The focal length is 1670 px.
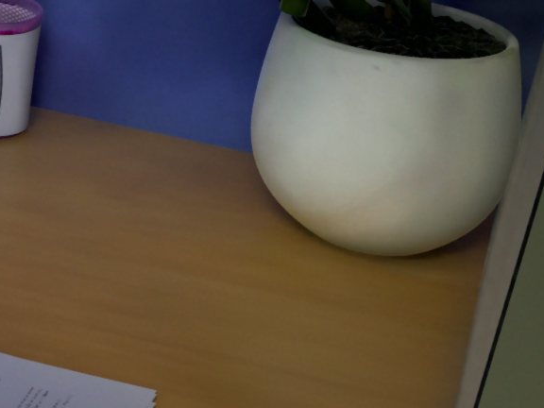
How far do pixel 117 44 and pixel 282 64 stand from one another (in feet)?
0.79

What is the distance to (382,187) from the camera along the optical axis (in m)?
1.14

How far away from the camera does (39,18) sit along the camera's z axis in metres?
1.29

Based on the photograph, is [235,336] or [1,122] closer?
[235,336]

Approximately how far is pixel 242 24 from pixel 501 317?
0.61 m

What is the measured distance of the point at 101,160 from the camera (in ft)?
4.27

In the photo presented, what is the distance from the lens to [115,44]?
1358mm

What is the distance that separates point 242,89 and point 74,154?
5.82 inches

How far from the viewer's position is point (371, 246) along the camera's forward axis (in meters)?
1.18

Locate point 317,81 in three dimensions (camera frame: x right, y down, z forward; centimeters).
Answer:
(3.1, -8.3, 113.5)

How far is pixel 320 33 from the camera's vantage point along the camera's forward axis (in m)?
1.17

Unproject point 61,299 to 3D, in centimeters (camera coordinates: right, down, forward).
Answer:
(-13.5, 6.2, 106.8)

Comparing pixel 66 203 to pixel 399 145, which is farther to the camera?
pixel 66 203

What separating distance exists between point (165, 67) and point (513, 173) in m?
0.35

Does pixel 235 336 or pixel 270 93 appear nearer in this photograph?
pixel 235 336

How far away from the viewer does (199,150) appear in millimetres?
1350

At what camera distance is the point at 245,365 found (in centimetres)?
102.2
